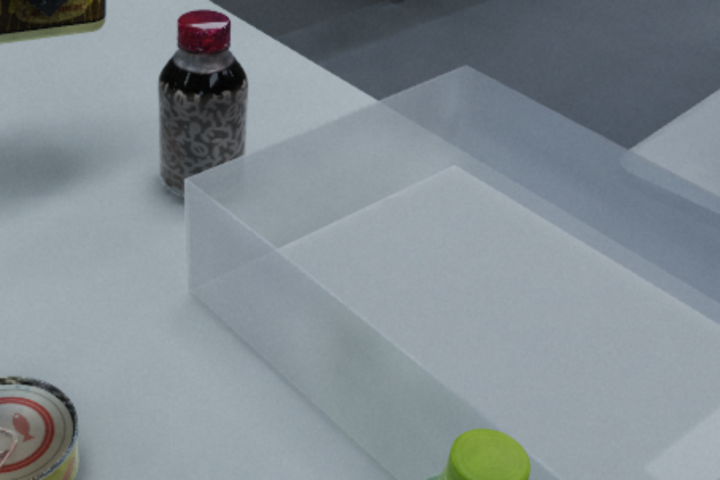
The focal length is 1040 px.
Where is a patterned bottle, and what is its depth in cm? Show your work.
Position in the image: (205, 123)
Opposite edges: (159, 120), (245, 120)
Span in pixels = 245 - 159 = 86 px
Actual span ≈ 6.3 cm
Distance = focal length × actual span / span in pixels = 1040 × 6.3 / 86 = 76.2 cm
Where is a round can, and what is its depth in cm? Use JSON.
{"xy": [21, 474], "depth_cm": 52.9}
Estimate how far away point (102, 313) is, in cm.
67.3
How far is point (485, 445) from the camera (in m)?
0.390
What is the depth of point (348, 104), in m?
0.905
